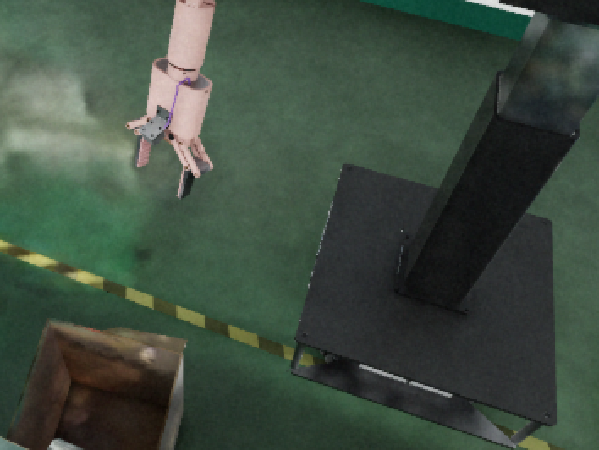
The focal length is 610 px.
The depth of point <344, 176> is 1.72 m.
Point <403, 323> lies at roughly 1.48 m from the camera.
Going straight from point <80, 237> to point <452, 88> covers 1.55 m.
The distance separating point <403, 323> and point <251, 344> is roughly 0.46 m.
For point <251, 344> versus point <452, 88>, closer to the camera is point <251, 344>.
The depth of point <293, 345> is 1.74 m.
The distance between the lens and point <291, 339> is 1.75 m.
